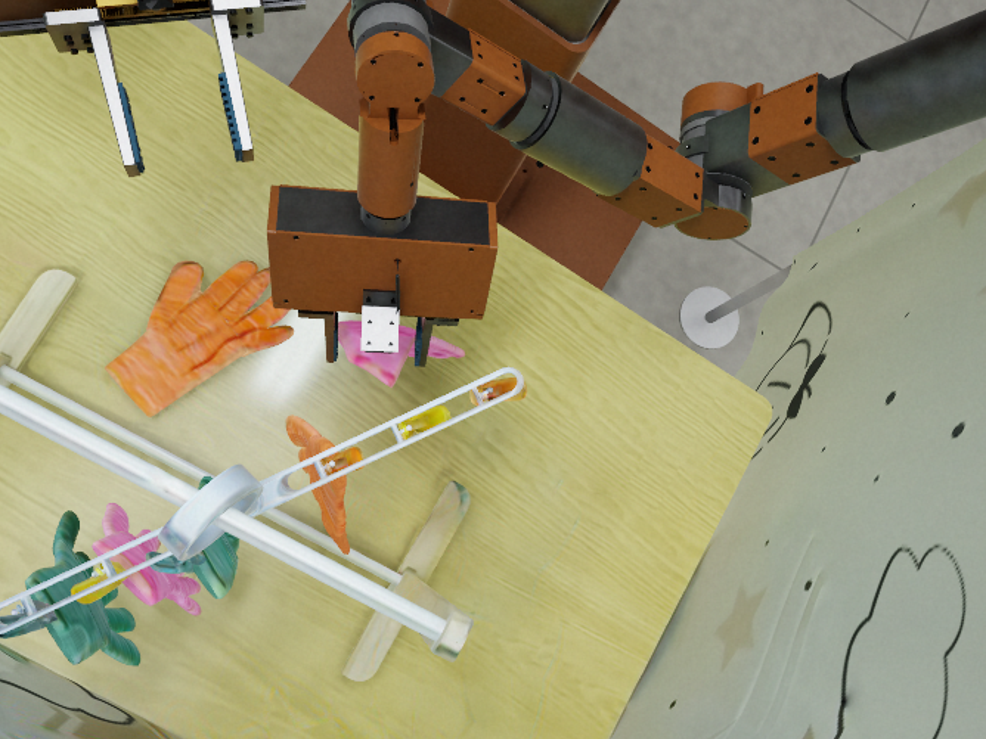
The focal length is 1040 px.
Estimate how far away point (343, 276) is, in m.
0.746
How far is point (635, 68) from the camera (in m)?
2.002
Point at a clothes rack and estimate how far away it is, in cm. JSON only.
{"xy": [16, 338], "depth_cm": 96.2}
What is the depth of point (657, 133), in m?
1.695
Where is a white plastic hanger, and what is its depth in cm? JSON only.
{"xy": [226, 494], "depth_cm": 57.3}
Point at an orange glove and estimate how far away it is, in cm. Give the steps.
Location: (200, 345)
Endpoints: (166, 281), (217, 371)
Size in the image = sqrt((217 - 166)**2 + (371 - 281)**2) = 103 px
Real size ~ 9.9 cm
Depth = focal length * real size / size in the image = 1040 * 9.9 / 103 = 100.0 cm
